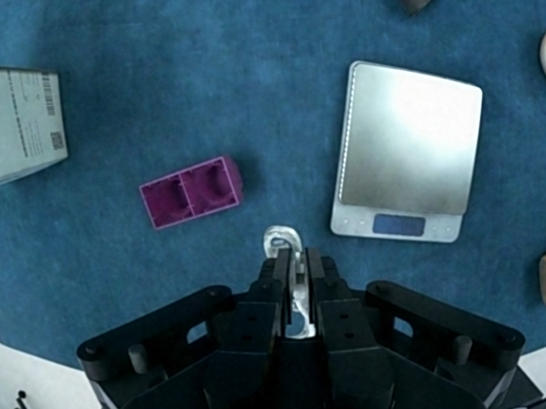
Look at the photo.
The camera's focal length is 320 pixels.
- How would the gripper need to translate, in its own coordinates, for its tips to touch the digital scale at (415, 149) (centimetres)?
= right by 8.1; up by 5.6; forward by 6.9
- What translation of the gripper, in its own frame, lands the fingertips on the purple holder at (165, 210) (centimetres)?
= left by 9.5; up by 1.3; forward by 6.5
